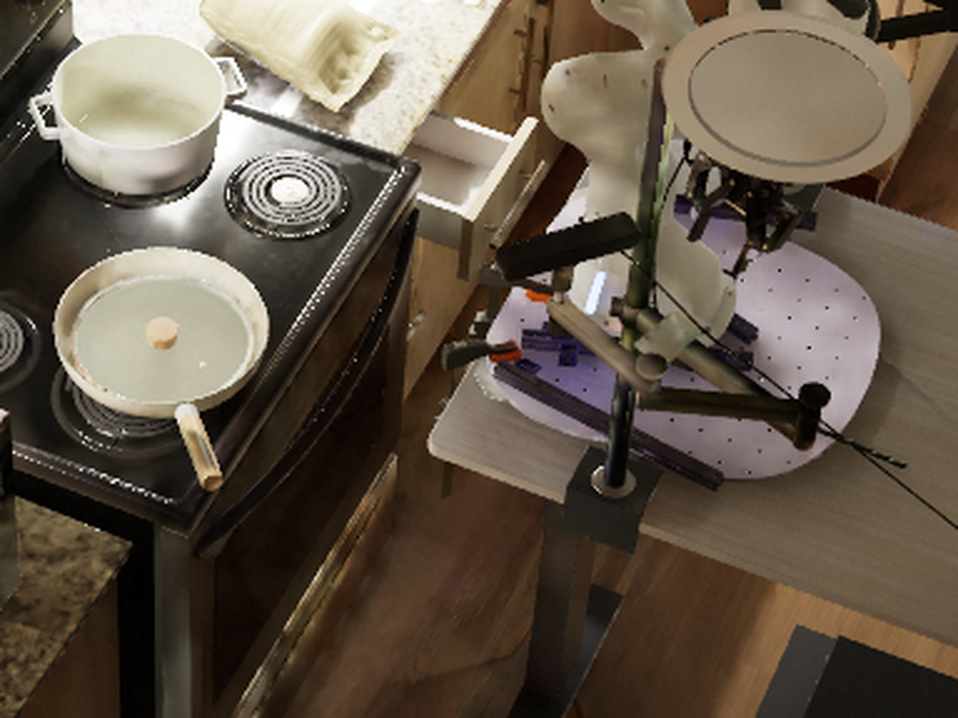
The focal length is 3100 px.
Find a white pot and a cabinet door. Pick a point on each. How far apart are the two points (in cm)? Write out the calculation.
White pot: at (116, 88), depth ~ 453.1 cm
Cabinet door: at (480, 100), depth ~ 504.3 cm
Difference across the image ~ 54.4 cm
Depth difference = 504.3 - 453.1 = 51.2 cm
Straight-line distance = sqrt(difference across the image**2 + depth difference**2) = sqrt(54.4**2 + 51.2**2) = 74.7 cm
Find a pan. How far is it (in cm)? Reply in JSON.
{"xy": [98, 275], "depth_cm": 424.8}
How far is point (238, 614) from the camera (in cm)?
438.9
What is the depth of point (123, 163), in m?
4.34
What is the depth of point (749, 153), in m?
2.27
